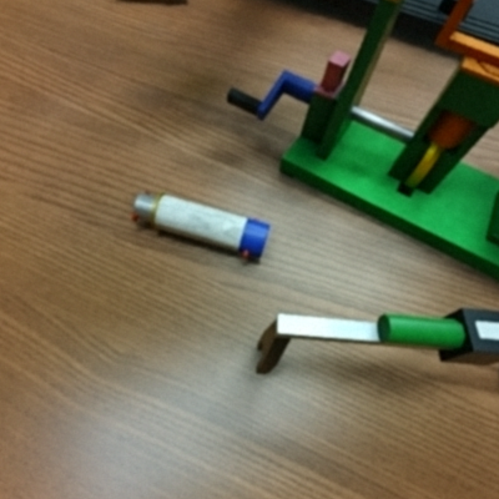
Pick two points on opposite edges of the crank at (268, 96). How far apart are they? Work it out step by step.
Real span ≈ 7.3 cm
Edge pixels: (238, 107), (312, 82)
Span in pixels = √((312 - 238)² + (107 - 82)²) = 78 px
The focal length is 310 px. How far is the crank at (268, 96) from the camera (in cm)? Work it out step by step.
Depth = focal length · real span / span in pixels = 310 · 7.3 / 78 = 29.0 cm
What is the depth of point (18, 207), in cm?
27.1
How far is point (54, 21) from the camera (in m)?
0.404
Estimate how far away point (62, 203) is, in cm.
27.7
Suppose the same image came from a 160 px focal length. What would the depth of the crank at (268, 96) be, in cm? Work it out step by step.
Depth = focal length · real span / span in pixels = 160 · 7.3 / 78 = 15.0 cm
